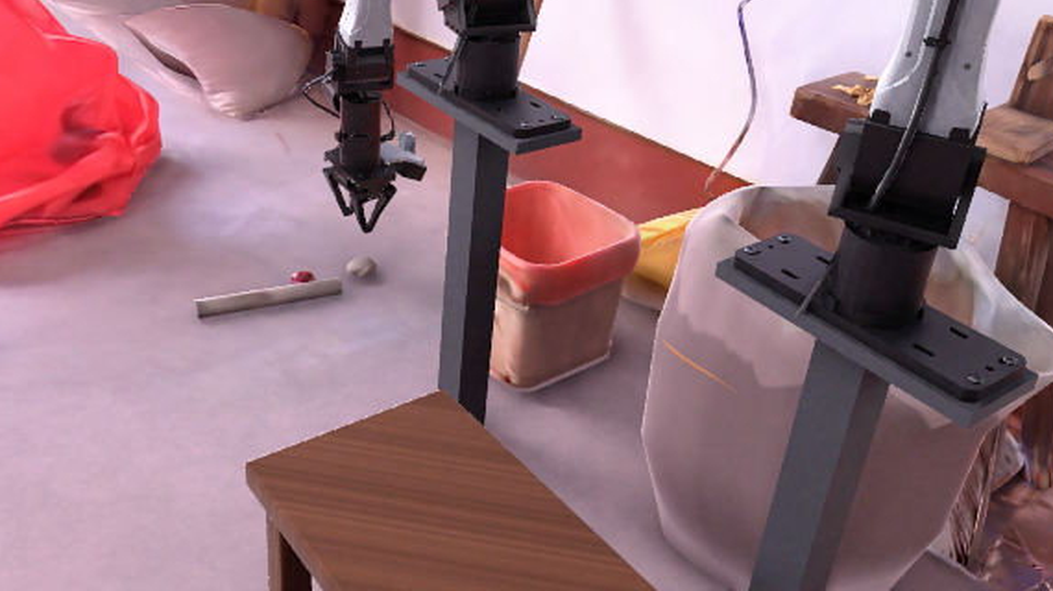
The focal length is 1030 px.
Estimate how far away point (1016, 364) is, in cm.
66.3
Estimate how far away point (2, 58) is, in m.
1.538
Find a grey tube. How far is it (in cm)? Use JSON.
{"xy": [235, 305], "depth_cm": 141.4}
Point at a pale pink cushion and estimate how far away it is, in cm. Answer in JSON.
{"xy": [226, 52], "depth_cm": 207.0}
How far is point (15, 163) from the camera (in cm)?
159.6
